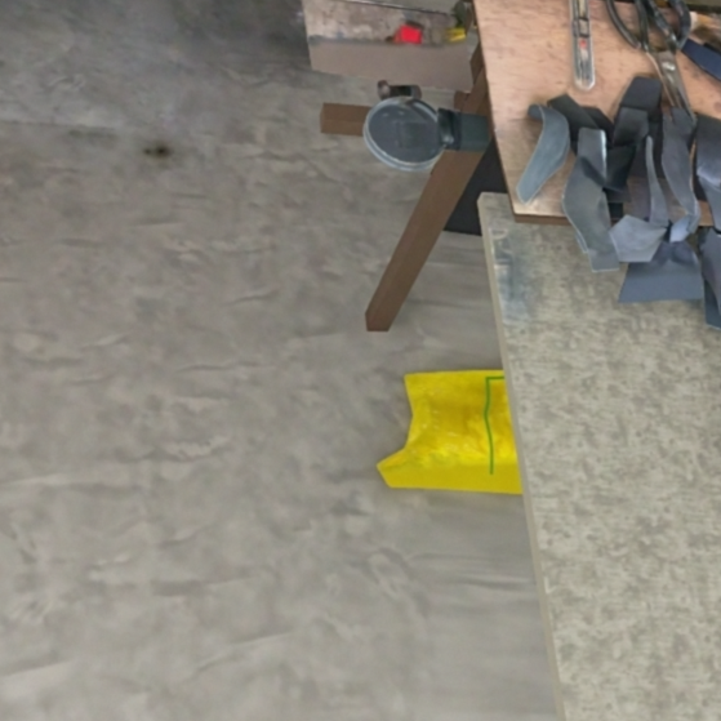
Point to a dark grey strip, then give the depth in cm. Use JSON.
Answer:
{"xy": [716, 130], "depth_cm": 109.9}

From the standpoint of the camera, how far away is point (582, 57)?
3.800 ft

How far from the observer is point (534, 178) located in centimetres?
104.2

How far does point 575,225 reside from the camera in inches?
40.12

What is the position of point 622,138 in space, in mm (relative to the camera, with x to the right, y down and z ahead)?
(298, -252, 1098)

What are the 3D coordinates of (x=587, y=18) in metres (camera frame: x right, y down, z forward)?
(0.281, -0.422, 1.183)

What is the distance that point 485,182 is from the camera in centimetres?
182.9

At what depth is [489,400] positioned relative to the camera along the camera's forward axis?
1752 millimetres

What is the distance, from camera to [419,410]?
1737 mm

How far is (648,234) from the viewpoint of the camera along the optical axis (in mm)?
1008

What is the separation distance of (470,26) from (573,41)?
3.779ft

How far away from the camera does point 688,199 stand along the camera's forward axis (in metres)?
1.013
